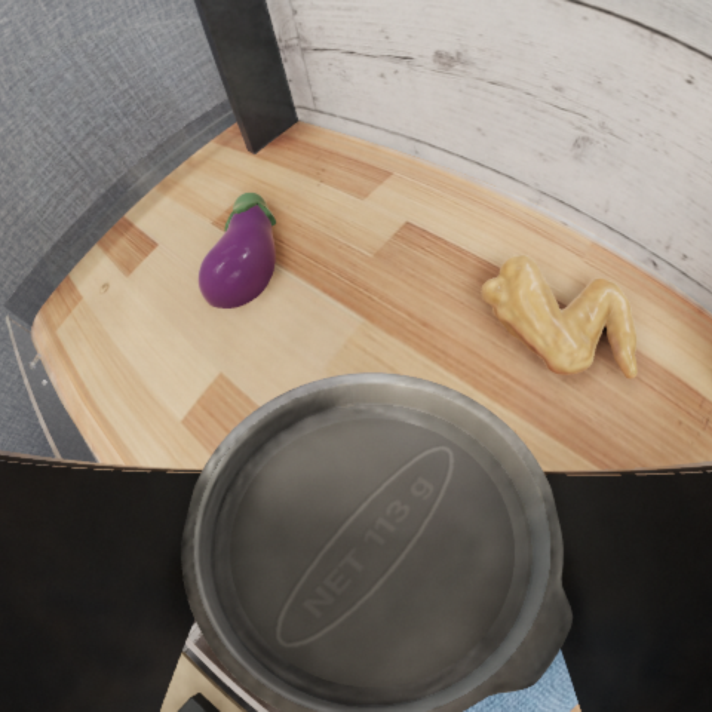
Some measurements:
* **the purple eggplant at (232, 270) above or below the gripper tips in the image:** Above
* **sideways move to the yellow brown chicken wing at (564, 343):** Right by 7 cm
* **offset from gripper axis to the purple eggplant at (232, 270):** Left by 7 cm, up by 2 cm
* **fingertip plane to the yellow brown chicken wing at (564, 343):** 7 cm
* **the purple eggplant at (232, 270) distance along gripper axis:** 11 cm
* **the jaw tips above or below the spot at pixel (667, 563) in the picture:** Above
